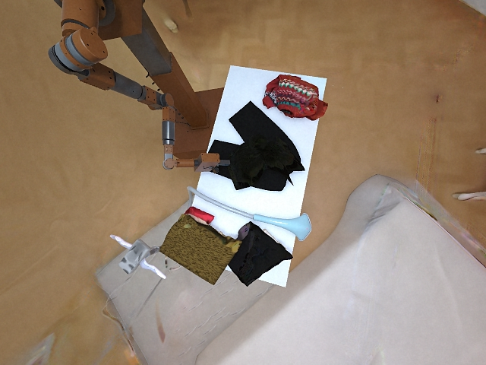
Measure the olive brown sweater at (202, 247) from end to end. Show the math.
Physical span ≈ 33.1 cm
Opposite edges: (170, 228), (228, 263)
Span in pixels = sqrt((228 - 170)^2 + (263 - 228)^2) = 68 px
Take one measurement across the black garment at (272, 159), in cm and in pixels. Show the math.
Physical span ≈ 35.1 cm
Opposite edges: (230, 163), (296, 157)
Span in pixels = sqrt((296 - 230)^2 + (163 - 157)^2) = 66 px
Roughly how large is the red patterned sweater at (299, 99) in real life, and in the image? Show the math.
Physical span ≈ 37.4 cm
Opposite edges: (266, 85), (325, 110)
Span in pixels = sqrt((325 - 266)^2 + (110 - 85)^2) = 64 px
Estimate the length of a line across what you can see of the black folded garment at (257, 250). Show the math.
Physical span ≈ 24.9 cm
Opposite edges: (235, 274), (271, 237)
Span in pixels = sqrt((271 - 235)^2 + (274 - 237)^2) = 52 px
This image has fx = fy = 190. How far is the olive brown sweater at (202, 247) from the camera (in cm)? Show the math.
Depth = focal length * physical span / span in pixels = 190 * 33.1 / 68 = 92.5 cm
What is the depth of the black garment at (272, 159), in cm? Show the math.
Depth = focal length * physical span / span in pixels = 190 * 35.1 / 66 = 101.0 cm
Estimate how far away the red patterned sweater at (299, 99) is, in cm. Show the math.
Depth = focal length * physical span / span in pixels = 190 * 37.4 / 64 = 111.0 cm
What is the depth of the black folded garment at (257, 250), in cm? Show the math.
Depth = focal length * physical span / span in pixels = 190 * 24.9 / 52 = 91.0 cm
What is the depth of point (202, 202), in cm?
108.2
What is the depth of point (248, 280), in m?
0.888
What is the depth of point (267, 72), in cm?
116.8
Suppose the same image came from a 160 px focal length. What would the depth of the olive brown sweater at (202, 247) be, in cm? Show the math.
Depth = focal length * physical span / span in pixels = 160 * 33.1 / 68 = 77.9 cm
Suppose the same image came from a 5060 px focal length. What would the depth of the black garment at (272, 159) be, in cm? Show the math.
Depth = focal length * physical span / span in pixels = 5060 * 35.1 / 66 = 2691.0 cm
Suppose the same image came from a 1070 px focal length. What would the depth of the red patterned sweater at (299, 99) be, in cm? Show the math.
Depth = focal length * physical span / span in pixels = 1070 * 37.4 / 64 = 625.3 cm
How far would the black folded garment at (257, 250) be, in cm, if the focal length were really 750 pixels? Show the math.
Depth = focal length * physical span / span in pixels = 750 * 24.9 / 52 = 359.1 cm
